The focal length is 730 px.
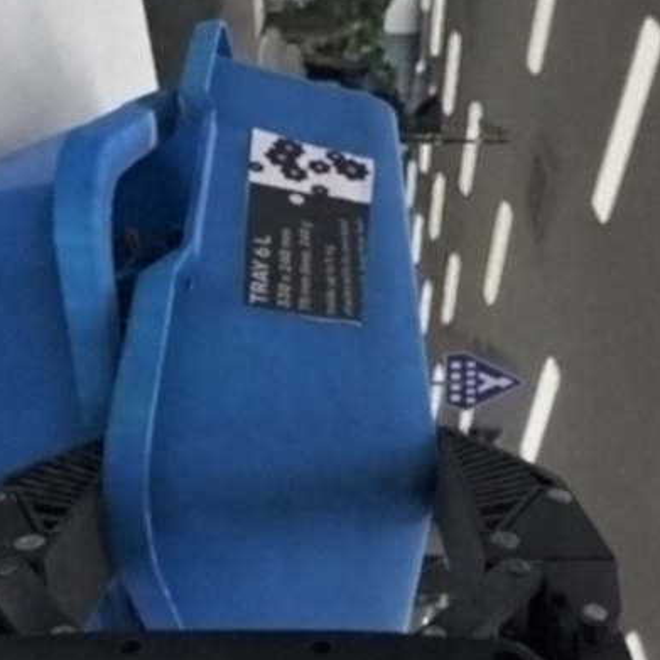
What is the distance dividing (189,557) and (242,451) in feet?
0.110

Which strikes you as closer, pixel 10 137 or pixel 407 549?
pixel 407 549

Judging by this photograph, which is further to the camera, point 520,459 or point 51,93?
point 51,93

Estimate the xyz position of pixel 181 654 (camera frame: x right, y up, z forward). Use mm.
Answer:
(-18, -38, 85)

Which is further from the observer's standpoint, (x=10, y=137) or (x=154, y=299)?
(x=10, y=137)

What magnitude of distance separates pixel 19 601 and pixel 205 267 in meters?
0.114

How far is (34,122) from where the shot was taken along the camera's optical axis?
34.0 centimetres

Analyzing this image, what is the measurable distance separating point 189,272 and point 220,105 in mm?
92

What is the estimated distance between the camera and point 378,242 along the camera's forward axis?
23.7 centimetres

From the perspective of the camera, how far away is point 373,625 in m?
0.246

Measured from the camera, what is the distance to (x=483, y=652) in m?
0.084

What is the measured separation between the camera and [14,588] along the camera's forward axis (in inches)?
4.72

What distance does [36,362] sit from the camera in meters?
0.208

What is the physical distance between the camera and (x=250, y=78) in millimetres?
291

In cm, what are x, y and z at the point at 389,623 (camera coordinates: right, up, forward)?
(2.1, -10.3, 25.0)

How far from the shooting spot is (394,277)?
22.9cm

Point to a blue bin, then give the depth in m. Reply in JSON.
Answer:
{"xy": [247, 400], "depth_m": 0.186}

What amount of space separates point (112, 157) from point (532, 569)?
145 millimetres
